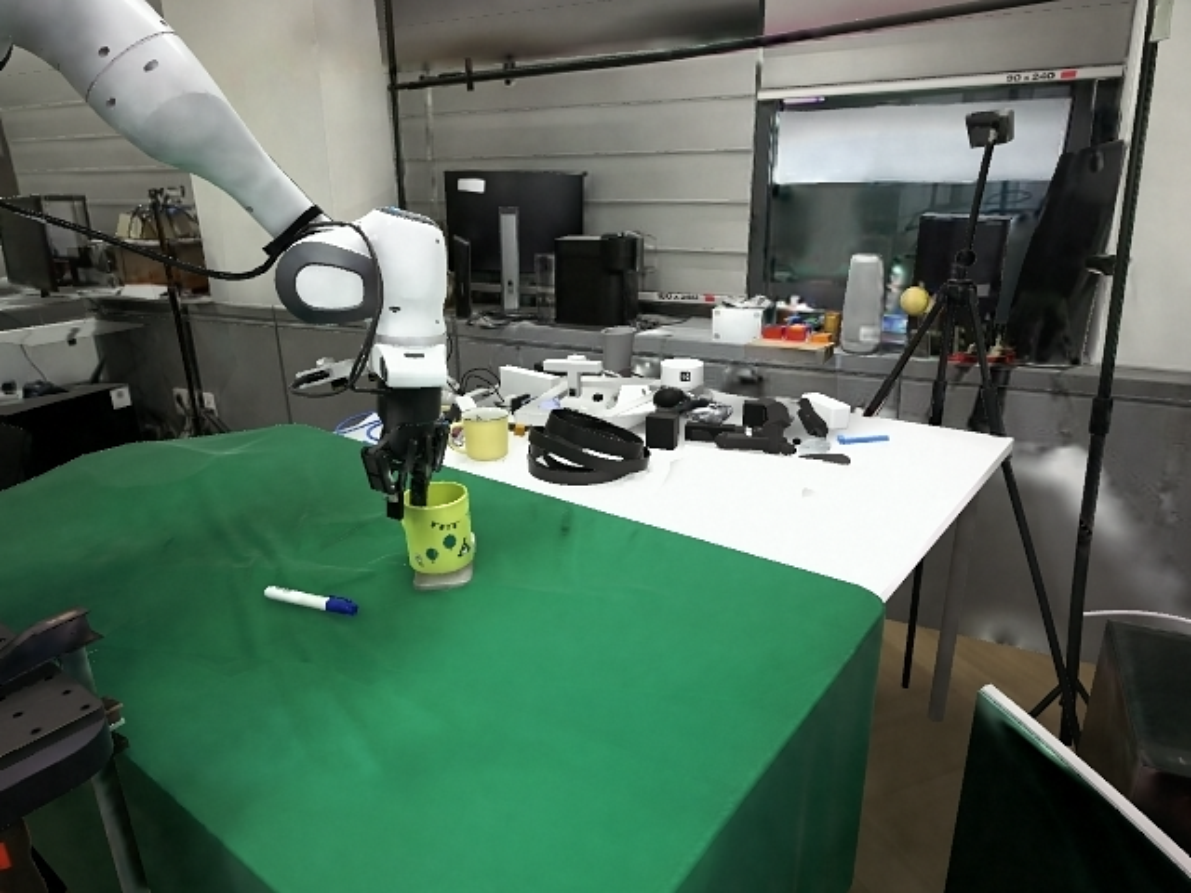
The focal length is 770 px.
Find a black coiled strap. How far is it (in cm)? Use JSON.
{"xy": [562, 477], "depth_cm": 138.0}
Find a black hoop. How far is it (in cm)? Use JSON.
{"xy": [568, 430], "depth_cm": 138.7}
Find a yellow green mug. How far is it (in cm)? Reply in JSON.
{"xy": [441, 531], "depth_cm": 98.1}
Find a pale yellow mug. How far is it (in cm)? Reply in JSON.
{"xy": [479, 434], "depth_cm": 148.3}
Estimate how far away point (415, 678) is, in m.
0.81
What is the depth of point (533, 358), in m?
2.57
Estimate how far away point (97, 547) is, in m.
1.11
